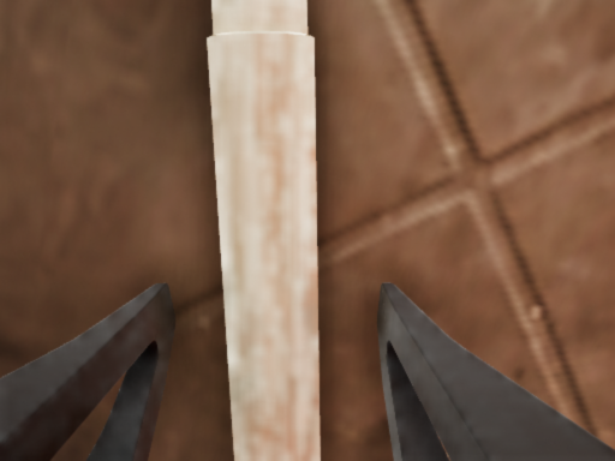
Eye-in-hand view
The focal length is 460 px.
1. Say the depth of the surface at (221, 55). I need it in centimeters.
8.8 centimeters.
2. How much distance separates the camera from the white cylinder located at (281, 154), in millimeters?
92 millimeters.
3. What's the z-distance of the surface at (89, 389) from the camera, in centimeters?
7.8 centimeters.
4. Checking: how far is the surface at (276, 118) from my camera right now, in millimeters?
90 millimeters.
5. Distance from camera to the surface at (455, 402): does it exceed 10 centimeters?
No.
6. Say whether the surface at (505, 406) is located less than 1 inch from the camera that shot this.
No.
